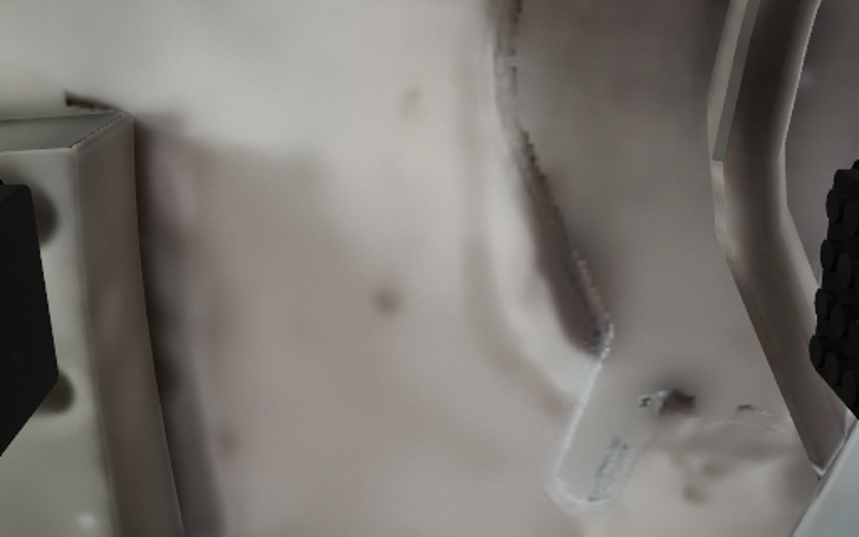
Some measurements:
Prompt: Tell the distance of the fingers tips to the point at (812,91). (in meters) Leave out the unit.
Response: 0.14

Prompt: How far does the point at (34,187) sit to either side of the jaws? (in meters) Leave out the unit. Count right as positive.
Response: -0.08

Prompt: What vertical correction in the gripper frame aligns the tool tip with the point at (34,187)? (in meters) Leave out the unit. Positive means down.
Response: 0.02

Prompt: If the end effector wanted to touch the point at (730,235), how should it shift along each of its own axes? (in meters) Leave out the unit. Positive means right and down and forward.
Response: [0.06, 0.03, 0.09]

